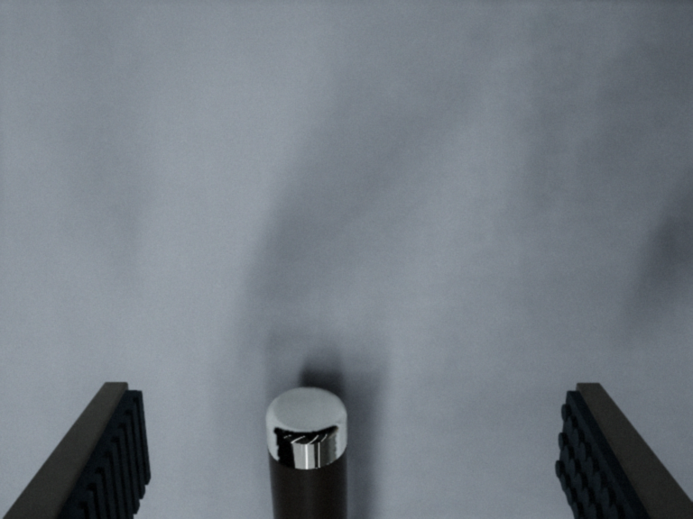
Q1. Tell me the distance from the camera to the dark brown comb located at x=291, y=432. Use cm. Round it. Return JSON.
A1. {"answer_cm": 17}

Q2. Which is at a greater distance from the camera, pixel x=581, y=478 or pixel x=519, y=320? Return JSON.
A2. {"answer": "pixel x=519, y=320"}

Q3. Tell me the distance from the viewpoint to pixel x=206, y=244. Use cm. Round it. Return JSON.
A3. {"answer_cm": 17}

